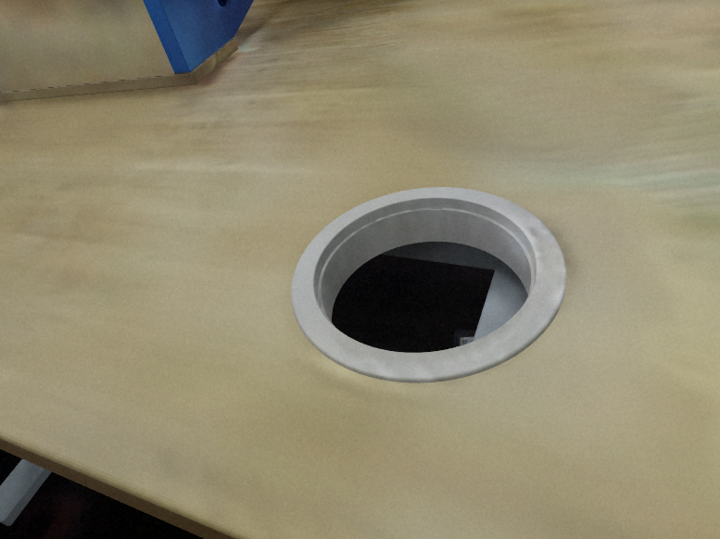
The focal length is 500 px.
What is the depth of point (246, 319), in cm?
17.9
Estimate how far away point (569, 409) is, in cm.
12.7
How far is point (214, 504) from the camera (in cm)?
13.0
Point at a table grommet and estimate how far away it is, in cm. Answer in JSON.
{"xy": [408, 215], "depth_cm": 20.9}
